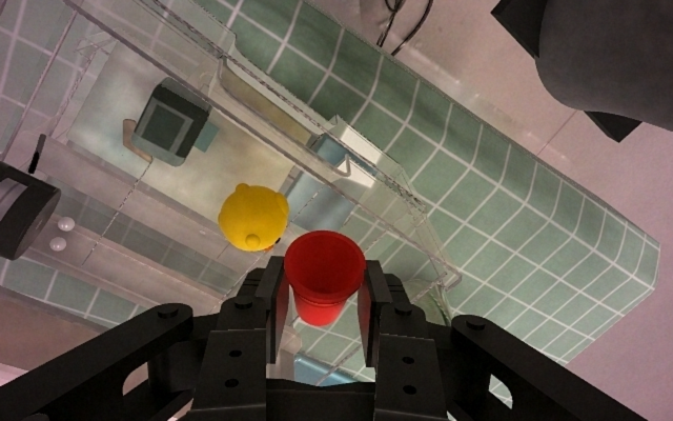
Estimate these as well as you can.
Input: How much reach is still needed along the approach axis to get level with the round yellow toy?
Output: Still 4.9 centimeters.
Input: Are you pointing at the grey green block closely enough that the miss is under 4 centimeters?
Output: No.
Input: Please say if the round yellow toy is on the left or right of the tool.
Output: Going by the photo, left.
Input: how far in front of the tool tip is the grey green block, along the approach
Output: About 3.9 centimeters.
